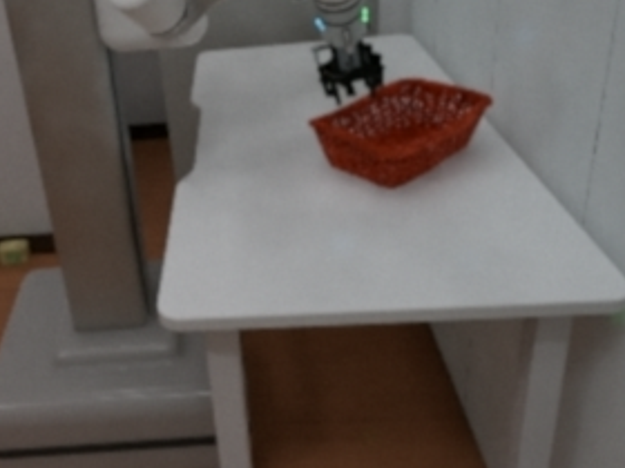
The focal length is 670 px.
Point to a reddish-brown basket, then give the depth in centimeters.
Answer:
(369, 161), 109.7 centimeters

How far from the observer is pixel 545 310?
89.5cm

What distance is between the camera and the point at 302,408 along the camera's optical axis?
173.2 cm

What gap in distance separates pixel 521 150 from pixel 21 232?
1.72m

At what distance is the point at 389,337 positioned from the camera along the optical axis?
6.413 feet

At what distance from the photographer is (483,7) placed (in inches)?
51.37

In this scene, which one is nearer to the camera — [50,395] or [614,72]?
[614,72]

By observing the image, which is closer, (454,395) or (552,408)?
(552,408)

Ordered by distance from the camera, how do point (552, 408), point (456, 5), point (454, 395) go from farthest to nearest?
point (454, 395), point (456, 5), point (552, 408)

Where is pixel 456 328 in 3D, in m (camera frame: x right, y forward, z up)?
(0.324, 1.738, -0.215)

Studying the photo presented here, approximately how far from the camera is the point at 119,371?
4.504 ft

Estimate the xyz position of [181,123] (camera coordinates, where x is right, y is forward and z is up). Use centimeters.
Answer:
(-40.6, 202.8, 34.2)

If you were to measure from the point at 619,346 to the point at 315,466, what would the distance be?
2.684ft

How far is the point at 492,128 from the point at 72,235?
0.82 metres

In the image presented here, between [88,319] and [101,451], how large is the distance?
26.0 cm

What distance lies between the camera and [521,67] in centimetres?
116.7

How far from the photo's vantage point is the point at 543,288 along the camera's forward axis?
2.985 feet

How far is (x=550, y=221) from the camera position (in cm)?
104.0
